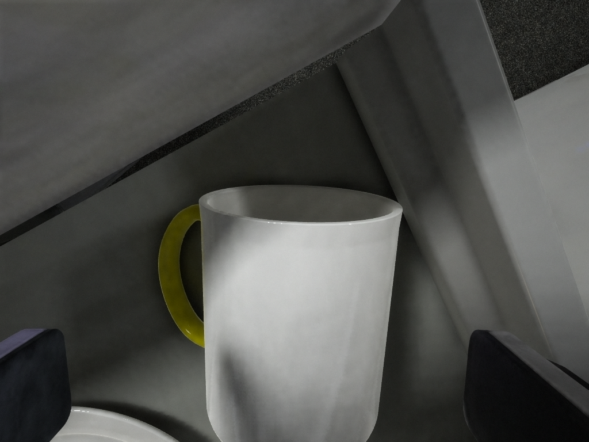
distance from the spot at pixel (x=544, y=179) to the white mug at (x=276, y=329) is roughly 34.5 centimetres
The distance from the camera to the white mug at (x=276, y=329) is 11.4 centimetres.
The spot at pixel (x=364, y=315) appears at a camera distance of 12.1 centimetres.
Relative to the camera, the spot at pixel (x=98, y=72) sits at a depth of 7.2 centimetres.
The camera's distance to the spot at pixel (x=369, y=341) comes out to 12.6 centimetres.
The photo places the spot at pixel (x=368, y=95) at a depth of 15.2 centimetres.
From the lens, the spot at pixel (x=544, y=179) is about 33.8 centimetres away.
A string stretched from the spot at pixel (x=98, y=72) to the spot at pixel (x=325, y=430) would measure 13.1 centimetres.
